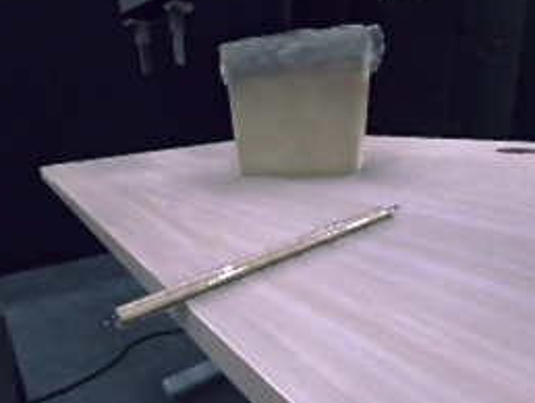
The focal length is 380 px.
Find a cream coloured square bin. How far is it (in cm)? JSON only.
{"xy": [276, 131], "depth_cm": 42.3}
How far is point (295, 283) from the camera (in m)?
0.19
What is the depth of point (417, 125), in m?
1.74
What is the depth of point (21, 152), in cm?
125.2
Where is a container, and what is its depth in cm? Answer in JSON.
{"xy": [270, 50], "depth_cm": 38.5}
